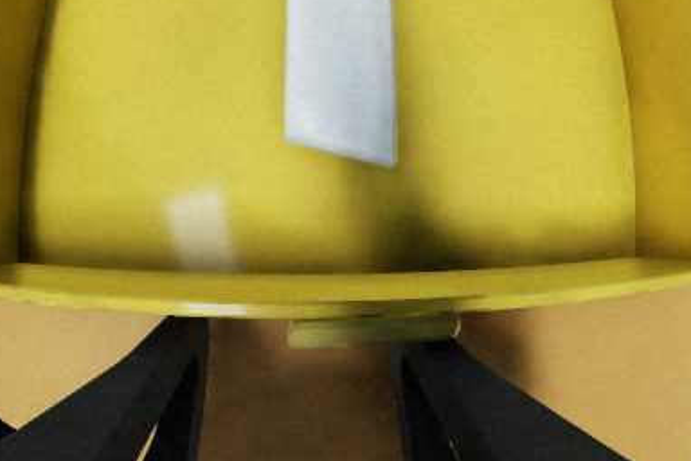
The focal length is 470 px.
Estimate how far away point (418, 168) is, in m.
0.122
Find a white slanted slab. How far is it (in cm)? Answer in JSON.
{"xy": [355, 8], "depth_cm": 12.1}
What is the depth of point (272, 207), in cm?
12.1
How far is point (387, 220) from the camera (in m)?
0.121
